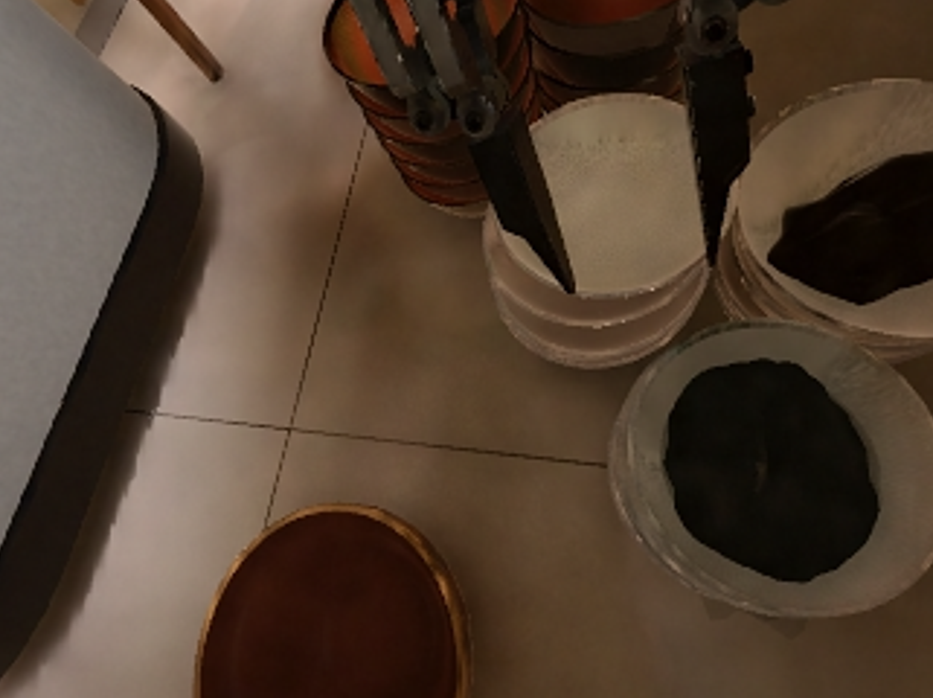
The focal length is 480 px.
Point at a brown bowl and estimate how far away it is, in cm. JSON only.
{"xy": [367, 693], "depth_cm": 31.2}
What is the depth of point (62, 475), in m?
0.347
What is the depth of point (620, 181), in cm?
27.6
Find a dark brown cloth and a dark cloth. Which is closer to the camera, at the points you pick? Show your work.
Dark brown cloth: pixel (858, 219), depth ≈ 22.4 cm
Dark cloth: pixel (794, 452), depth ≈ 20.1 cm
Compare the depths: 20.1 < 22.4
Closer to the camera: dark cloth
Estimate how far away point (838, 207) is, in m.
0.235
